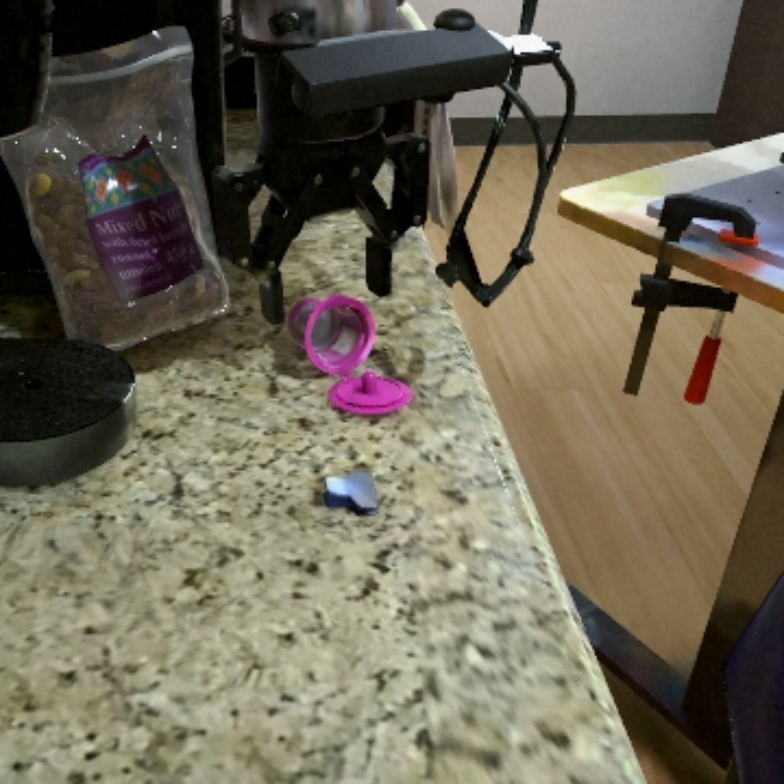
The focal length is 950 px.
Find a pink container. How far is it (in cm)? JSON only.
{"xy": [345, 338], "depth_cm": 65.0}
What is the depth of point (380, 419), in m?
0.59
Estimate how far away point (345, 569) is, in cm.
47.5
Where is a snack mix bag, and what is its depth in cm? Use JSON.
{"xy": [118, 157], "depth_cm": 63.5}
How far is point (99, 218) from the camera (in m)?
0.62
